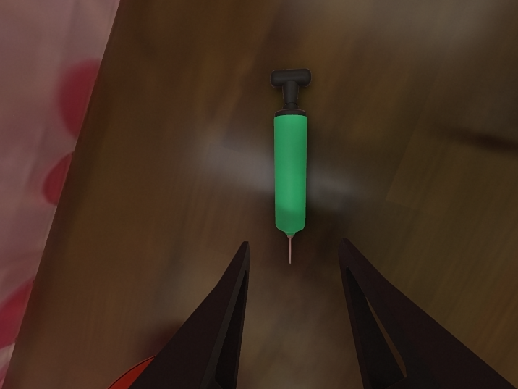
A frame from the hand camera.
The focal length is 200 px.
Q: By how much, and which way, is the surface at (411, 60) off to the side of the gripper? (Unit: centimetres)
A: I'd say 10.8 centimetres to the right.
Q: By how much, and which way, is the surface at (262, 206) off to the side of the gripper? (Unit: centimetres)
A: I'd say 2.6 centimetres to the left.
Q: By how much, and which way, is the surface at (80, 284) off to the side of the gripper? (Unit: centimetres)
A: I'd say 25.5 centimetres to the left.
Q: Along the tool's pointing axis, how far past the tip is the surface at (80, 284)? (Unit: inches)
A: Estimated 2.0 inches.
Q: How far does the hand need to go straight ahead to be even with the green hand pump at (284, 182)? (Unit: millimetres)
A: About 66 millimetres.
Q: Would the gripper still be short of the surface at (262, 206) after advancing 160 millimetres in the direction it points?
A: No.
